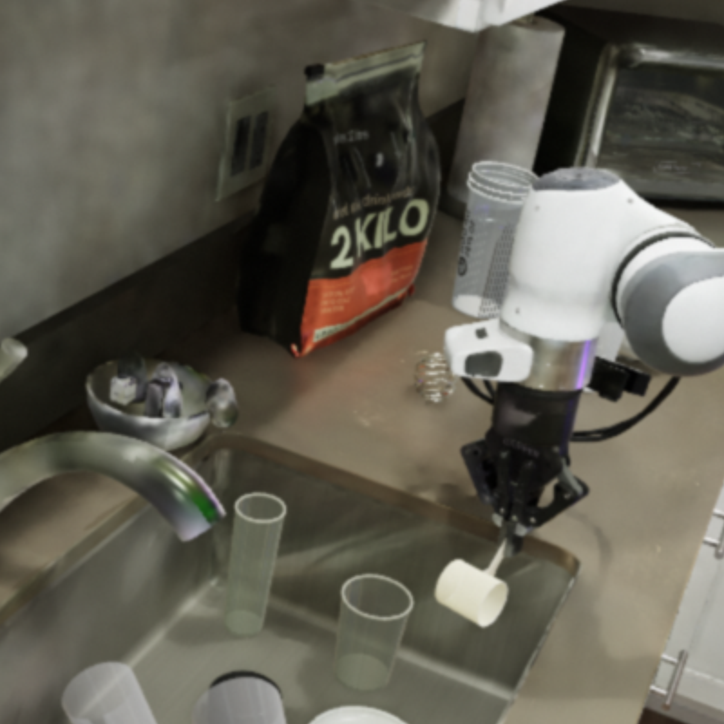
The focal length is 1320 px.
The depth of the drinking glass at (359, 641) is 1.27 m.
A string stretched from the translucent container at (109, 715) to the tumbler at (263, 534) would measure 0.24 m.
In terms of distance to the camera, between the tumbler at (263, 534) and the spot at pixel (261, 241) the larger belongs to the spot at pixel (261, 241).
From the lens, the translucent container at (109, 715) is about 1.14 m away.
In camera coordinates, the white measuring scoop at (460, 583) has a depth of 1.19 m.
